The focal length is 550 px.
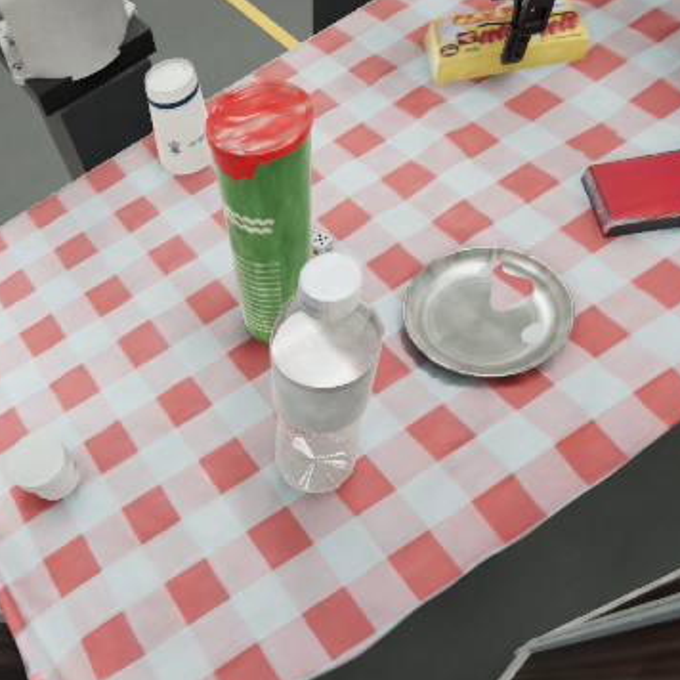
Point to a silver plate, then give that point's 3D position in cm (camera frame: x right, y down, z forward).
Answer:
(463,346), at (10.2, 1.3, 53.3)

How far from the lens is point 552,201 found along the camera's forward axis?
63.4 centimetres

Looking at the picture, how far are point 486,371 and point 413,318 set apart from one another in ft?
0.265

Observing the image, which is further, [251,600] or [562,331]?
[562,331]

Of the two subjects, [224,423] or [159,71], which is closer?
[224,423]

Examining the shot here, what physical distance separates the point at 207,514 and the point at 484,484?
0.731 feet

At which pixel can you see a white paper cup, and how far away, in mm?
(178, 142), 646 mm

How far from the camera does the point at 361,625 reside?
1.260ft

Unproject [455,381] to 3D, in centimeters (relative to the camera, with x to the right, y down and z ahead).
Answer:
(9.4, 4.2, 51.3)

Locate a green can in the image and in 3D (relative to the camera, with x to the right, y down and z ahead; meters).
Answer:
[285,239], at (-0.044, -0.069, 0.436)

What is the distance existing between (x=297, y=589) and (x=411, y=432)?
0.165m

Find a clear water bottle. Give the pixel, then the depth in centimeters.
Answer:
(314, 361), 31.0 centimeters

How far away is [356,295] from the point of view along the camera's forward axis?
29.8cm

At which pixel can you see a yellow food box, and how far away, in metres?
[467,56], 0.727 metres

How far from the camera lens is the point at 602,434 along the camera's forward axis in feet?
1.595

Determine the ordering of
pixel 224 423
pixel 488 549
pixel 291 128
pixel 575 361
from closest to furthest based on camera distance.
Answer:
pixel 291 128 < pixel 488 549 < pixel 224 423 < pixel 575 361

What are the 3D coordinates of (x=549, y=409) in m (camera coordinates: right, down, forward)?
(0.163, 0.064, 0.494)

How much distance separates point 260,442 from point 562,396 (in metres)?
0.249

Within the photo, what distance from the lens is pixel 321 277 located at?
11.73 inches

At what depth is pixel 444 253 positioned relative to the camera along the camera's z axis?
59.7cm

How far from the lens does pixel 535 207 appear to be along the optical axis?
631 mm

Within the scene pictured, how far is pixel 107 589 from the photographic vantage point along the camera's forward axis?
0.386 m
